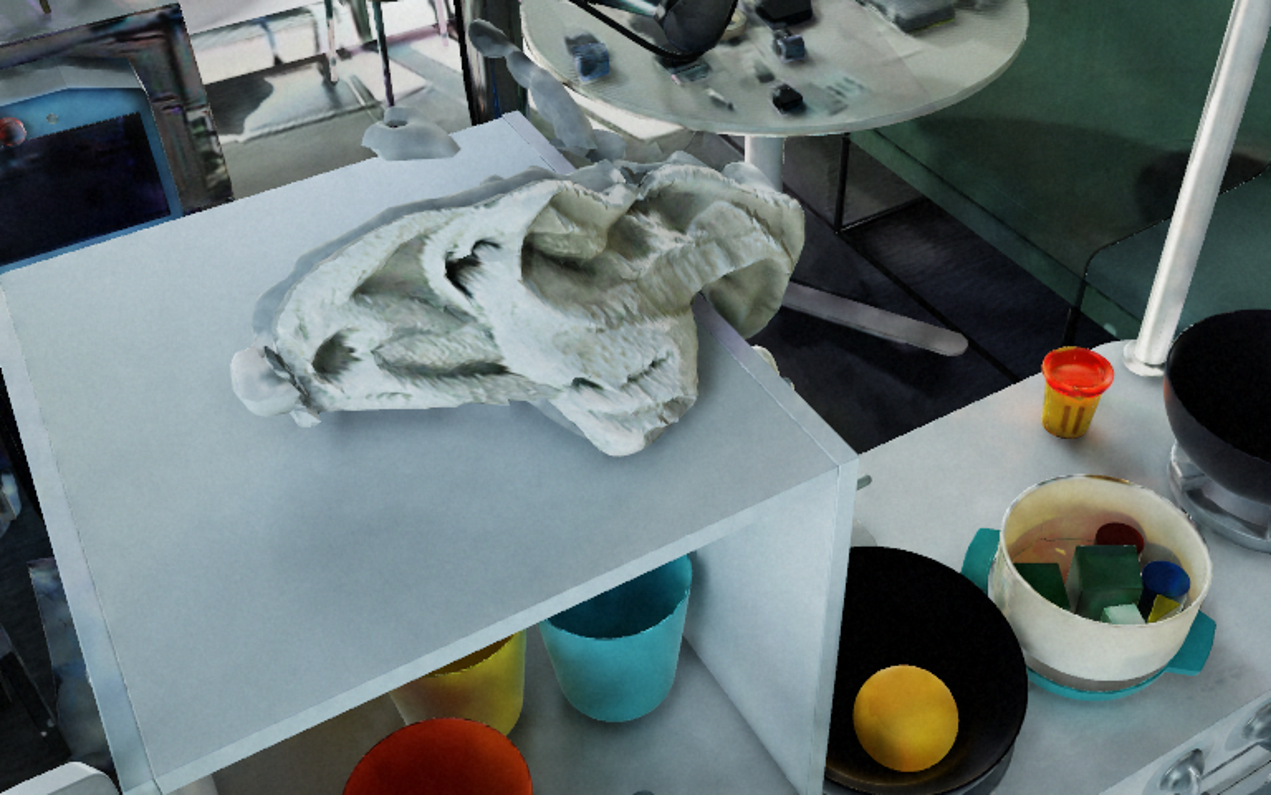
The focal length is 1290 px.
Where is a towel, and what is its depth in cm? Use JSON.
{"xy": [467, 289], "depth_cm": 46.1}
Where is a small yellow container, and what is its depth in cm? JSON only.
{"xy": [1068, 413], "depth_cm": 95.9}
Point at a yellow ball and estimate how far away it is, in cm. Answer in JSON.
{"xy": [911, 732], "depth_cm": 75.7}
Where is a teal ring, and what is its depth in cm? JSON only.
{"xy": [1194, 653], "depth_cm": 80.2}
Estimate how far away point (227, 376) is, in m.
0.494
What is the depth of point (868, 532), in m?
0.898
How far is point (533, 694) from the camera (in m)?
0.644
